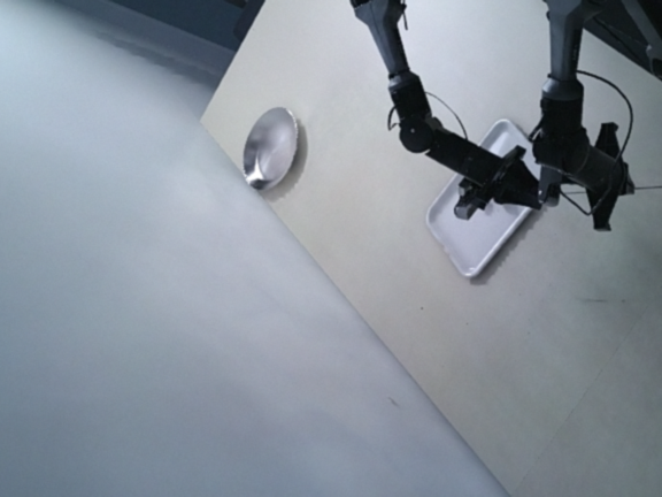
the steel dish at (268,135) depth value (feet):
8.9
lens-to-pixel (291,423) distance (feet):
5.9
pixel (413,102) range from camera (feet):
6.4
